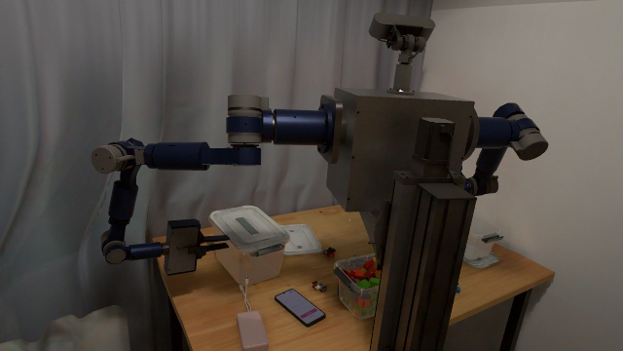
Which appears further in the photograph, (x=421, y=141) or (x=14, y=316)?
(x=14, y=316)

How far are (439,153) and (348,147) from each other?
202 millimetres

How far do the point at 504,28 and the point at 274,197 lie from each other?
122.8 cm

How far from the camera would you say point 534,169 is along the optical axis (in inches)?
59.74

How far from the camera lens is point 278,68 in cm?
156.4

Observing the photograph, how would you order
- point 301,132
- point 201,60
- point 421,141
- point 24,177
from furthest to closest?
point 201,60 → point 24,177 → point 301,132 → point 421,141

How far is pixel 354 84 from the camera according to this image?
180.3cm

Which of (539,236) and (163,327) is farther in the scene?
(163,327)

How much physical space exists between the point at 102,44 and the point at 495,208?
1.642m

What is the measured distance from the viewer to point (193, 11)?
1.334 m

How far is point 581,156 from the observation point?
137.3 cm

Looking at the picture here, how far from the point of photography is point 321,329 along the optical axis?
108.3 cm

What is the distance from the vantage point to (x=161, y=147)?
84.4cm

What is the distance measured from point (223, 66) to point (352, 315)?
99.9 cm

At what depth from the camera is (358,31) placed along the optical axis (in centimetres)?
172.5

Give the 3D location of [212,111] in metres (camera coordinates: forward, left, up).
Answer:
(1.452, 0.386, 0.249)

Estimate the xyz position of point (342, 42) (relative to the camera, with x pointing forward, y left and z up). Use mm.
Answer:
(1675, -138, 598)
